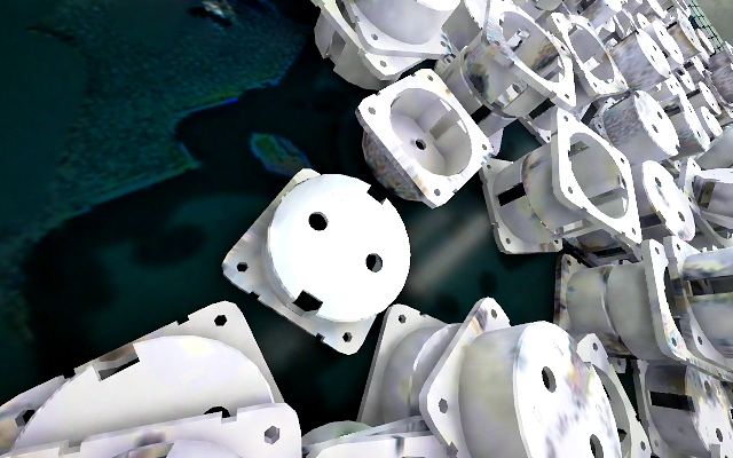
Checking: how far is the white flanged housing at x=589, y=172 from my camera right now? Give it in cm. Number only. 13.8
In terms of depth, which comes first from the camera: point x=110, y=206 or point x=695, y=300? point x=110, y=206
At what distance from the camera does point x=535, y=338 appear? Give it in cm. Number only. 7.3
